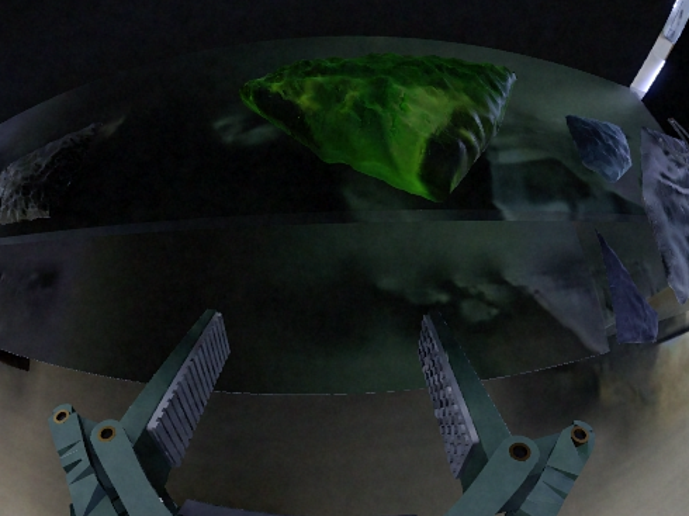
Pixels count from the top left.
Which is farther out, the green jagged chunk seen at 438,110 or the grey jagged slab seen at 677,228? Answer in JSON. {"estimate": "grey jagged slab"}
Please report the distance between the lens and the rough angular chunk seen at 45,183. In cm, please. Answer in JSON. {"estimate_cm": 24.6}
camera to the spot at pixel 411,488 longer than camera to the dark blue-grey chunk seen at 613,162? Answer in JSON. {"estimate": true}
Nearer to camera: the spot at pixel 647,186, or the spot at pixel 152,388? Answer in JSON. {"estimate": "spot at pixel 152,388"}
